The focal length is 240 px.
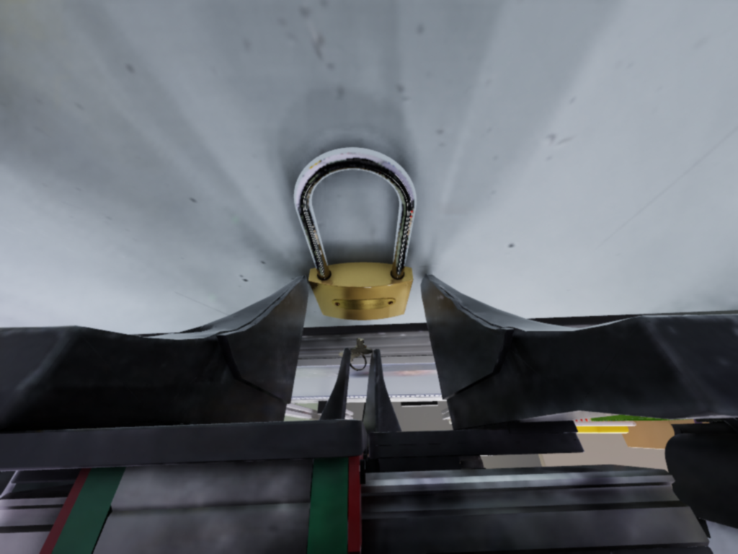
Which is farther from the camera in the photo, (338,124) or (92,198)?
(92,198)

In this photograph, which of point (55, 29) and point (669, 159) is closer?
point (55, 29)

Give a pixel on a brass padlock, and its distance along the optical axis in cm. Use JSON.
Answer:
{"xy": [387, 295], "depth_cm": 13.8}

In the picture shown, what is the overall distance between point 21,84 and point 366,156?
9.8 centimetres

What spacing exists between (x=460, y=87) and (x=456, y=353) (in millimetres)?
90

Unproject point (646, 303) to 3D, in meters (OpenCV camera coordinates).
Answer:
(0.211, 0.020, 0.184)

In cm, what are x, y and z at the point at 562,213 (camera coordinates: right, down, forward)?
(8.7, -2.9, 10.8)

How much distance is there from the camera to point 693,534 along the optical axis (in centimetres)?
2.6

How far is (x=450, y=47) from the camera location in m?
0.061

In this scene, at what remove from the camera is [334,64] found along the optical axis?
6.4 centimetres

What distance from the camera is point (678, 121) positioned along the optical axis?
76 millimetres

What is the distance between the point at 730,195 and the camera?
100 mm

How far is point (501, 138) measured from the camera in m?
0.080

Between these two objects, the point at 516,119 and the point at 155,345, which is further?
the point at 516,119

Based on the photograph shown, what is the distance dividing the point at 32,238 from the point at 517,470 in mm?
212

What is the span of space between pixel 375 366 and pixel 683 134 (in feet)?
0.658

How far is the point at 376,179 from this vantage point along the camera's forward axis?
9.3 centimetres

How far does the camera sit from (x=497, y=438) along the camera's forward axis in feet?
0.222
